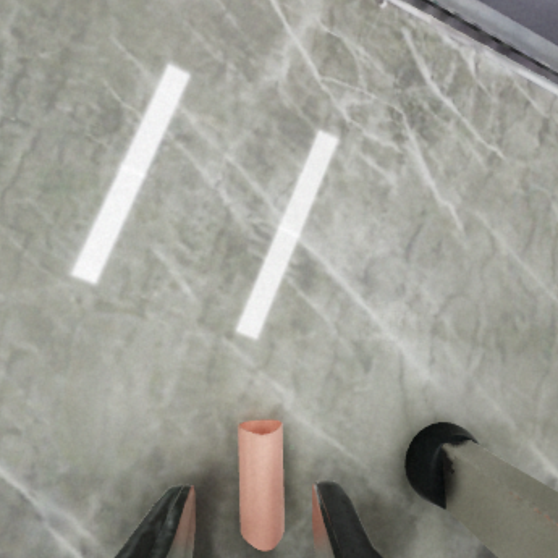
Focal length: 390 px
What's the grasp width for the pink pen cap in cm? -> Somewhere near 1.2 centimeters.
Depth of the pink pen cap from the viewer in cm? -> Estimated at 10.3 centimeters.
